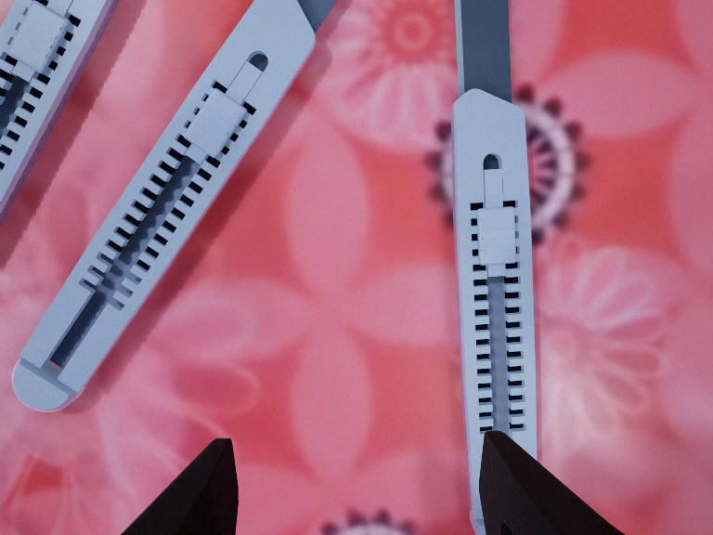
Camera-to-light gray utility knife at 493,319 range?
20.4 centimetres or so.
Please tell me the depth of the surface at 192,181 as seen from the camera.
The camera is 19.1 centimetres from the surface at 192,181.
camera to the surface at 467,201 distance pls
Somewhere near 19.3 centimetres.
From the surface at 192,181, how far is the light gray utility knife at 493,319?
Around 10.7 centimetres.
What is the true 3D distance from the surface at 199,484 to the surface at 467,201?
It comes to 13.2 centimetres.
